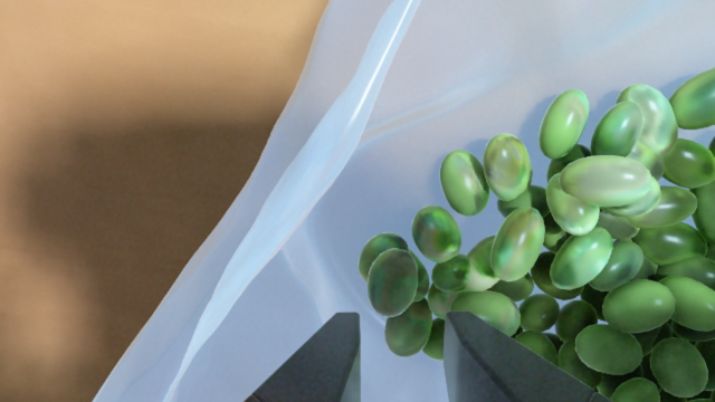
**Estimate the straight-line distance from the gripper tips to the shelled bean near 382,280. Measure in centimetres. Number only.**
1.6

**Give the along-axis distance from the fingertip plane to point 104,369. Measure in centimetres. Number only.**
4.5

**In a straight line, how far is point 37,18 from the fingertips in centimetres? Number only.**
10.2

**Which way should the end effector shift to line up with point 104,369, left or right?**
left

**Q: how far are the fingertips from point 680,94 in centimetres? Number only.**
7.1

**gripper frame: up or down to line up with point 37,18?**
up

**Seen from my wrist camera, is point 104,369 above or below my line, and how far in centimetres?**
down: 3.5

